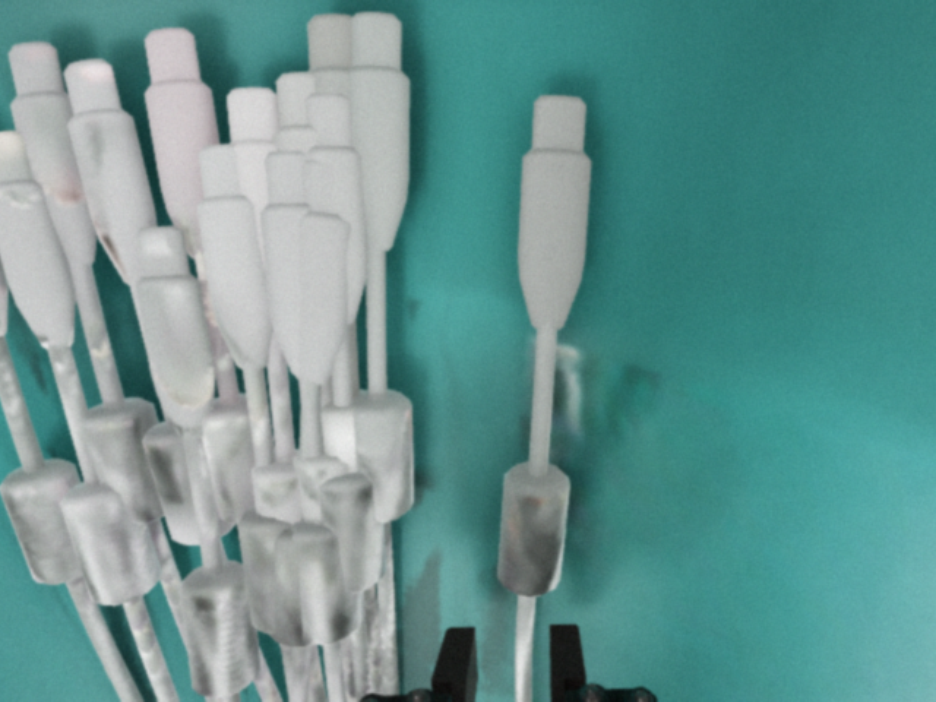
How far ahead of your fingertips is the surface at (196, 319), counting only the way the gripper faces in mm? Tell me briefly.
Answer:
Roughly 7 millimeters.
Fingertips: closer than 40 millimeters to the surface at (237, 398)? Reply YES or NO.
Answer:
NO
how much to nudge the hand left or right for the surface at (196, 319)
Give it in mm. Tell me briefly.
Answer:
Roughly 76 millimeters left.
Checking: how far is the surface at (62, 215) from my camera right now in mm? Tell me briefly.
Answer:
About 154 millimeters.
Where does the surface at (62, 215) lie vertically with respect to the gripper's line of approach, according to the wrist camera in mm? Answer in a sentence.
Answer:
The surface at (62, 215) is 109 millimeters up.
What side-to-side motion aligns the claw with the surface at (62, 215) in mm? Tell me briefly.
Answer:
Looks like 109 millimeters left.
